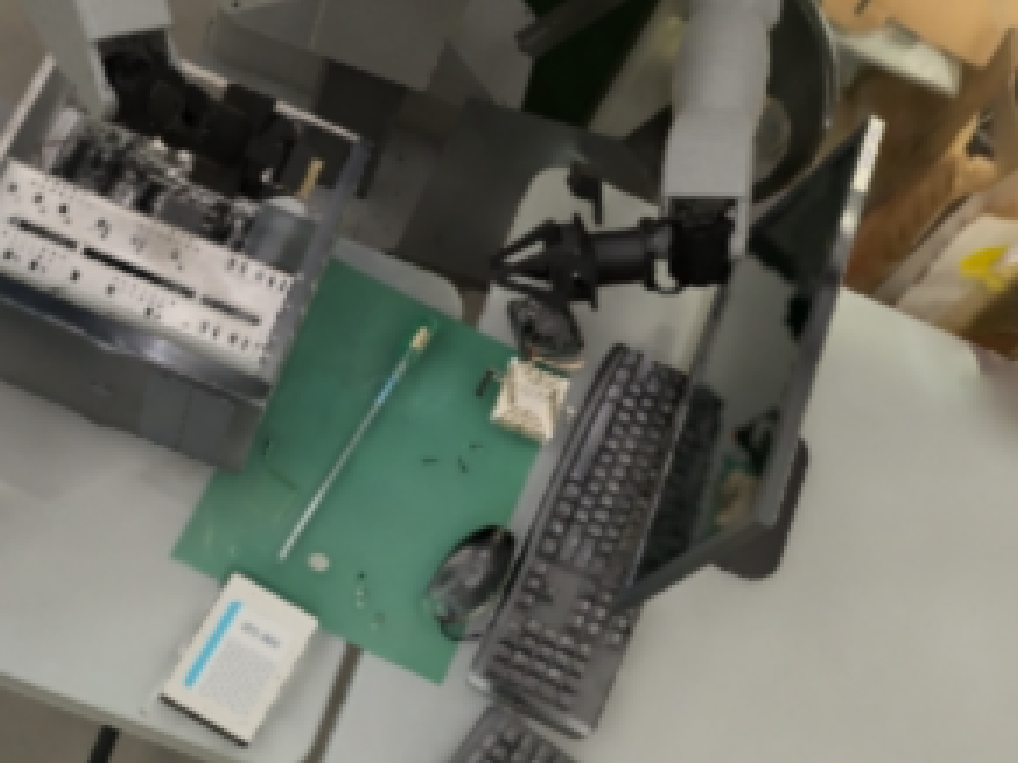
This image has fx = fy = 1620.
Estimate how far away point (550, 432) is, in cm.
179.2
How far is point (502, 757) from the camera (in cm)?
163.4
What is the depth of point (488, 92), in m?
2.44
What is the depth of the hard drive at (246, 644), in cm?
164.2
